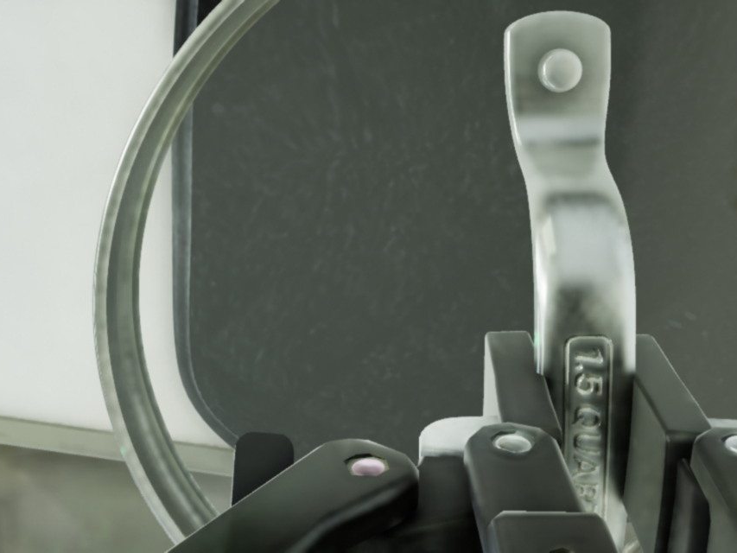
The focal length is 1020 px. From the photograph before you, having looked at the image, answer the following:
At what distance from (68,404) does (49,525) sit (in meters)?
0.060

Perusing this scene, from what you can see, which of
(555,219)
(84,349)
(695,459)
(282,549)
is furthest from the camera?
(84,349)

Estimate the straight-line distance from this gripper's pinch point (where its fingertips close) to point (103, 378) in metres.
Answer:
0.086

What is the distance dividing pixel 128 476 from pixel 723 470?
23.9cm

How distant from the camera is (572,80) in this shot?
0.164 meters

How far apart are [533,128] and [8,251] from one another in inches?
6.64

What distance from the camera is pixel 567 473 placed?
0.119 metres

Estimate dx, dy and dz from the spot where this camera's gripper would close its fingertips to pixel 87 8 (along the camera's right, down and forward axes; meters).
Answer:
(-0.103, -0.086, 0.084)

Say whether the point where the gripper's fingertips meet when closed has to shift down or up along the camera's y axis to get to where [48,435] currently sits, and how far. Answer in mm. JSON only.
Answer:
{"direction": "down", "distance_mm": 27}

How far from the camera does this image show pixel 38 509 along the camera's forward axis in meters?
0.330

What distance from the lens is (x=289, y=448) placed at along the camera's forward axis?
14.7cm

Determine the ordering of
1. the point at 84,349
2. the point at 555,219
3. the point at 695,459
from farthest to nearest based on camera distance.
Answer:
1. the point at 84,349
2. the point at 555,219
3. the point at 695,459

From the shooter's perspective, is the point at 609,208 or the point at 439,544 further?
the point at 609,208

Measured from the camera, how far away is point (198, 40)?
17.3cm

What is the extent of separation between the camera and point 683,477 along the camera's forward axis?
0.131 m

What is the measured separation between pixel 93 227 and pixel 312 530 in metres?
0.186

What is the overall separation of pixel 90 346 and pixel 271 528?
0.632 feet

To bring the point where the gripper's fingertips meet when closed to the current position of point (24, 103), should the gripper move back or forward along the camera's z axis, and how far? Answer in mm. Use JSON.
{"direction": "forward", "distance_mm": 93}

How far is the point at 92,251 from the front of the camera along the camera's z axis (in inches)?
10.94

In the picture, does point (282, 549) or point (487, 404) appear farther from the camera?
point (487, 404)

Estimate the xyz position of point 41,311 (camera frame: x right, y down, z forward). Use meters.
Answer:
(-0.091, 0.010, 0.285)

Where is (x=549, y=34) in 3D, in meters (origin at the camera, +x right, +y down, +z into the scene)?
(0.030, -0.039, 0.166)

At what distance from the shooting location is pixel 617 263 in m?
0.148

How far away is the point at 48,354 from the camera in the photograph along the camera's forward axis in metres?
0.289

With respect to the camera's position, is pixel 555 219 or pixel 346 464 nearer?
pixel 346 464

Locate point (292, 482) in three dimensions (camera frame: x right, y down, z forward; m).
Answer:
(-0.009, 0.024, 0.116)

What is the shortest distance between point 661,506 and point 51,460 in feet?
0.769
